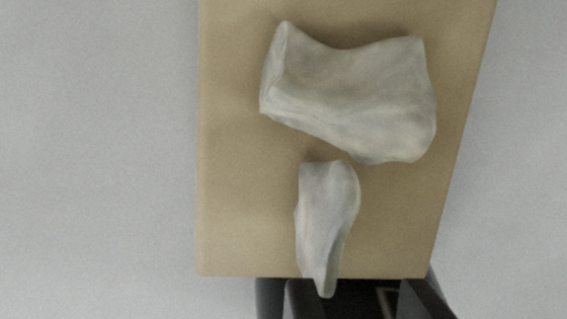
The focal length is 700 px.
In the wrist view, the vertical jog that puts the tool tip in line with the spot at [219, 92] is 4.9 cm up.
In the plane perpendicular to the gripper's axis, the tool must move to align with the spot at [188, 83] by 4.3 cm to the left and 4.3 cm up.
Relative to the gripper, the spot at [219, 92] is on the left.
